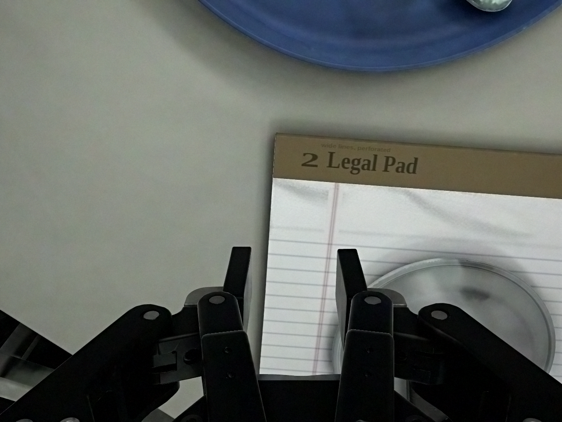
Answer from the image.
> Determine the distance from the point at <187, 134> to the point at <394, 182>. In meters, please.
0.112 meters
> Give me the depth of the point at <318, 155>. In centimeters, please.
28.5 centimeters
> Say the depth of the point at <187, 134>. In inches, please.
11.4 inches
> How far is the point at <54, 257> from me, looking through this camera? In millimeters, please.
318 millimeters
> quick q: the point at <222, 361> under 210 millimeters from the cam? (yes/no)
yes
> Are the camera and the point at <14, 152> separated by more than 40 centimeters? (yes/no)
no
